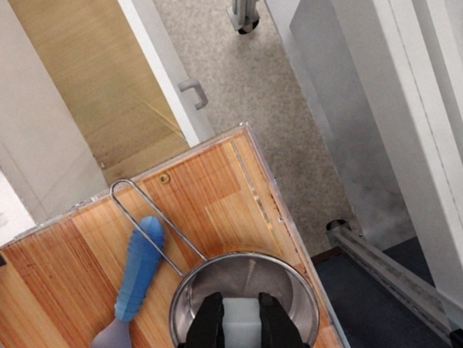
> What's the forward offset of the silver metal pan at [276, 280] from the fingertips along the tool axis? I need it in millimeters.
About 23 millimeters, forward only.
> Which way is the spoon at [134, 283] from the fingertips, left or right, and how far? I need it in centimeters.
7.8 centimeters to the left, roughly.
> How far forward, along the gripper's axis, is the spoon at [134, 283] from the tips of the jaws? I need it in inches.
0.6 inches ahead.
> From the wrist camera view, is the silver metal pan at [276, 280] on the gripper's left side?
no
